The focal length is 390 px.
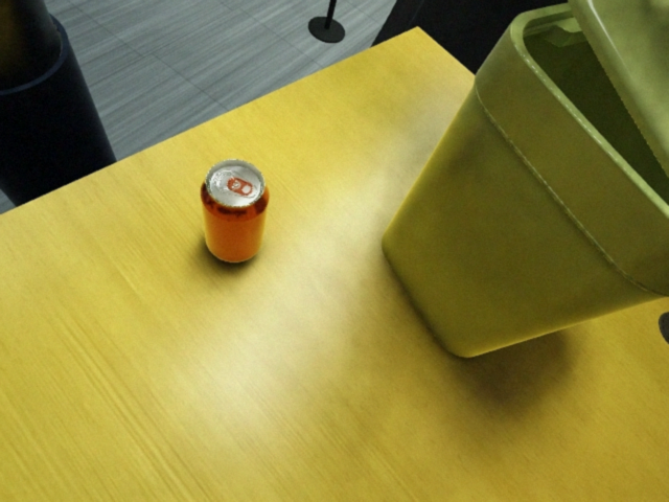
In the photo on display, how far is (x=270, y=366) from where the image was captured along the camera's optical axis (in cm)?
40.8

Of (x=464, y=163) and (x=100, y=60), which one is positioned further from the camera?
(x=100, y=60)

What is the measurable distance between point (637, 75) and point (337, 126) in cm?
41.2

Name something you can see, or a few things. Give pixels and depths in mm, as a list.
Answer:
- orange pop can (238,241): 398 mm

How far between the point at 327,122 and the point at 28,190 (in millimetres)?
461

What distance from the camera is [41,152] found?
53.5 centimetres

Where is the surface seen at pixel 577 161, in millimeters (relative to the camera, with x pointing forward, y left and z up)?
(241, -149, 55)

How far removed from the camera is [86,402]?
1.172ft

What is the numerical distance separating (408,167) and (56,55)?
18.77 inches

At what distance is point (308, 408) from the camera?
399 millimetres

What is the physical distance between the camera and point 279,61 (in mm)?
1705

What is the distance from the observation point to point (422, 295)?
17.81 inches

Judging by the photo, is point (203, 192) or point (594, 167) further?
point (203, 192)

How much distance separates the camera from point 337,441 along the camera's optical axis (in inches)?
15.39

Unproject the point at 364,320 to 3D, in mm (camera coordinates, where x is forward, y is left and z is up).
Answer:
(455, -34, -80)

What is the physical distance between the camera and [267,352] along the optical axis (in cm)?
41.3

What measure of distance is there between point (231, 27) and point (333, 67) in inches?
53.73

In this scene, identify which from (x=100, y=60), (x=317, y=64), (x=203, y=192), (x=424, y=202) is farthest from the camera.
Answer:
(x=317, y=64)
